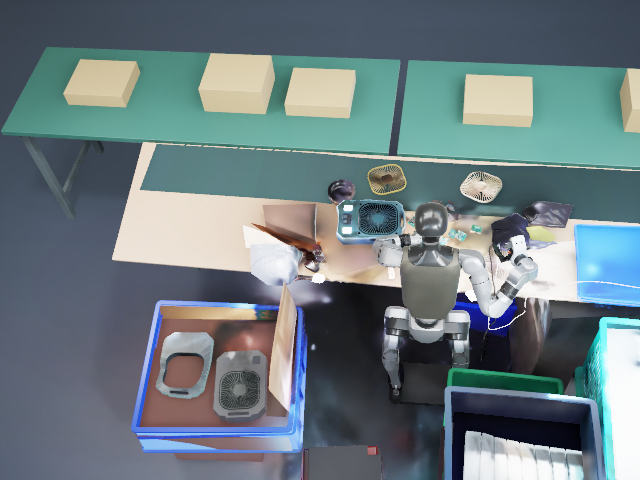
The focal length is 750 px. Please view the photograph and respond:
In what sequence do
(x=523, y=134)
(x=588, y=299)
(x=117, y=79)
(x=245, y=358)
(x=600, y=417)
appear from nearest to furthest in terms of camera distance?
(x=600, y=417)
(x=588, y=299)
(x=245, y=358)
(x=523, y=134)
(x=117, y=79)

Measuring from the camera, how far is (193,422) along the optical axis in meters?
2.898

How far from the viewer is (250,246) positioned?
10.011 feet

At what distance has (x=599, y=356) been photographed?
2702 mm

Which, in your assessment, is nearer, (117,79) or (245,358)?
(245,358)

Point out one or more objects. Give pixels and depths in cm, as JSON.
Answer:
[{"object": "tan fan grille", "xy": [481, 187], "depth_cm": 316.2}, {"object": "blue grey fan", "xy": [383, 217], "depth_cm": 305.9}, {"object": "thin brown sheet", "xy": [285, 240], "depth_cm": 309.4}, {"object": "blue crate", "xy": [154, 446], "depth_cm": 296.2}]

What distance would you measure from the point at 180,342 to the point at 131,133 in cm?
108.6

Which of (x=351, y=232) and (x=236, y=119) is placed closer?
(x=351, y=232)

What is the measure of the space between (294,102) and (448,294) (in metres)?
1.317

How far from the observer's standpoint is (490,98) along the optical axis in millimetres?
3380

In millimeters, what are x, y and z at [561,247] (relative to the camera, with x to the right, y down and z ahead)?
(955, 30, 2961)

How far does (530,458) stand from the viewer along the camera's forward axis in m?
2.568

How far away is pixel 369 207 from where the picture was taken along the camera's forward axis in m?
3.096

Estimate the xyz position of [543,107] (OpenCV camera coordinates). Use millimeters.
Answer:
(1022, -606, 3422)

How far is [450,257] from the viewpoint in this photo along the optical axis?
2.545 metres

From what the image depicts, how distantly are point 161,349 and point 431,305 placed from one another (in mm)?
1158

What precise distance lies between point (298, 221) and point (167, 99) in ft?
3.491

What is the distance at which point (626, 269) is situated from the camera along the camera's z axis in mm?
2873
